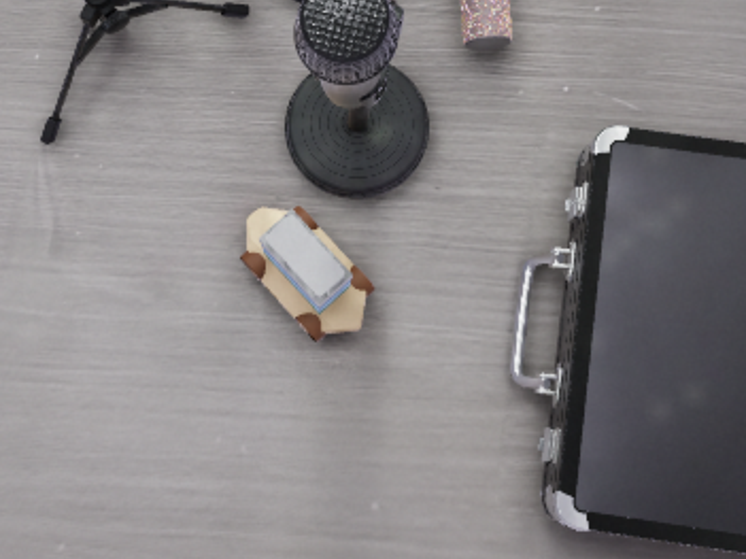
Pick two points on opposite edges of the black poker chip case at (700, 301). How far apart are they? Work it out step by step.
Real size ≈ 29.4 cm
Opposite edges: (669, 541), (722, 140)
Size in the image = √((722 − 669)² + (541 − 140)²) = 404 px
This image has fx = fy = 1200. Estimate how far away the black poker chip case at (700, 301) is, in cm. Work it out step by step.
Distance = focal length × real size ÷ size in the image = 1200 × 29.4 ÷ 404 = 87.3 cm
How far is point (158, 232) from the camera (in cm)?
96.1
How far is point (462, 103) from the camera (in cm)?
97.1
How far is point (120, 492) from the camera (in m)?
0.927
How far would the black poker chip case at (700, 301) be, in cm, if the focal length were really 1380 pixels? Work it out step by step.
Distance = focal length × real size ÷ size in the image = 1380 × 29.4 ÷ 404 = 100.4 cm
